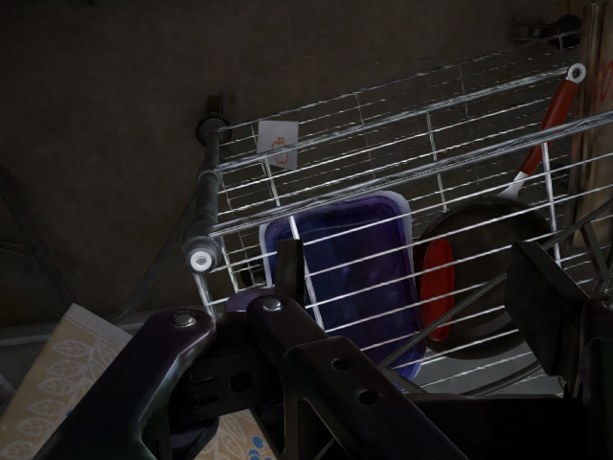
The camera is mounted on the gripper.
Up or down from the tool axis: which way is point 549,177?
It's down.
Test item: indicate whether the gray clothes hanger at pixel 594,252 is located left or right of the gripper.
Right, as far as I can tell.
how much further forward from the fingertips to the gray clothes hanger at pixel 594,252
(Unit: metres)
0.325 metres from the fingertips.
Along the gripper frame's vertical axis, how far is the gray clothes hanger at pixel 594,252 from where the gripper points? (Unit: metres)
Move 0.143 metres down.
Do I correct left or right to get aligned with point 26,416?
Left, no doubt.
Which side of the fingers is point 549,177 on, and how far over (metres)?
I'd say 0.199 metres to the right.
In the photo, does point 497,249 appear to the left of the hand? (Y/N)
N
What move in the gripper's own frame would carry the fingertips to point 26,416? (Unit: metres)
The TCP reaches point 26,416 after a tool-frame translation of 0.200 metres to the left, 0.162 metres down and 0.126 metres forward.
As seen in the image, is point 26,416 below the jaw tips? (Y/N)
Y.
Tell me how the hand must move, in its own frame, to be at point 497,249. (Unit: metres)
Shift 0.155 metres to the right, 0.140 metres down and 0.327 metres forward.
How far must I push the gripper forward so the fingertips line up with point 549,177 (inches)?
Around 13.4 inches to go.
